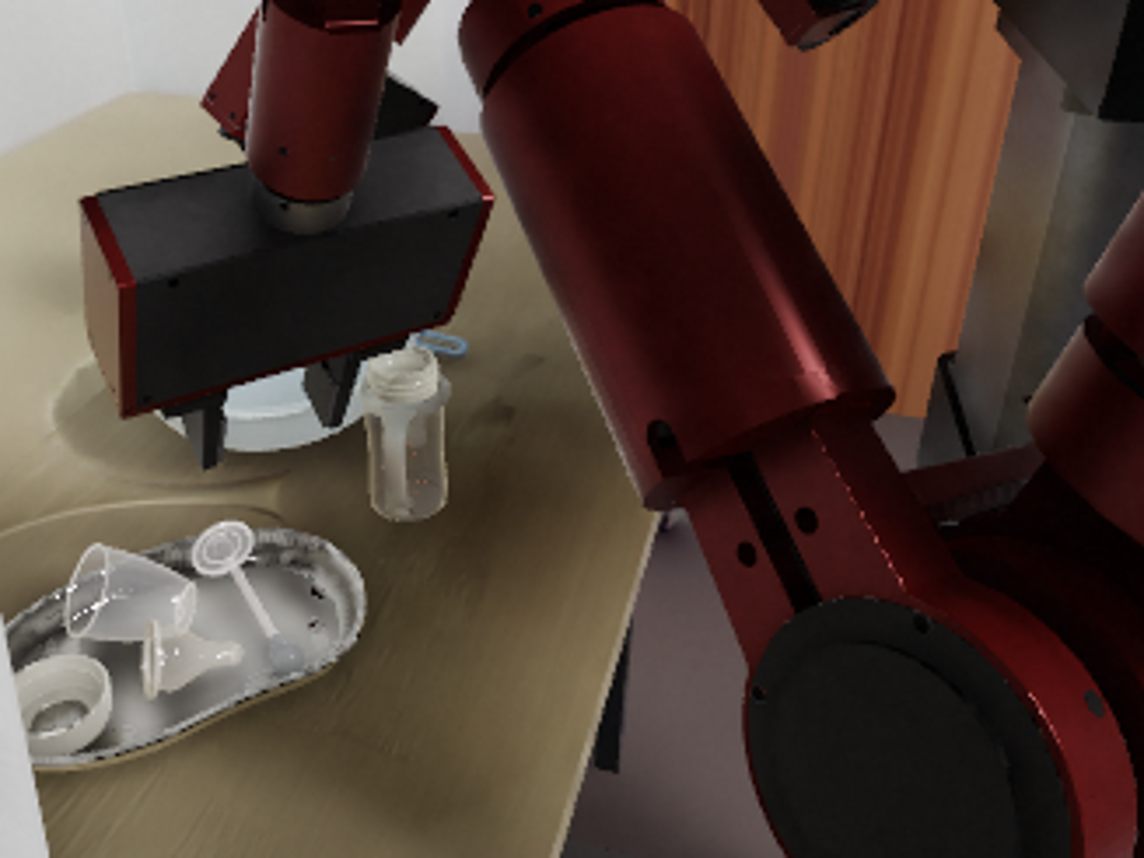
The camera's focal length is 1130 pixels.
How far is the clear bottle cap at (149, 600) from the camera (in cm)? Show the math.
True size ≈ 6.2 cm
Endpoints: (70, 587), (195, 608)
Size in pixels = √((195 - 70)² + (608 - 587)²) = 127 px
Depth = focal length · true size / size in pixels = 1130 · 6.2 / 127 = 55.2 cm
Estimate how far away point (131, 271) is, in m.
0.380
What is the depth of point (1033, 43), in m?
0.575
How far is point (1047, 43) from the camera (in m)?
0.551
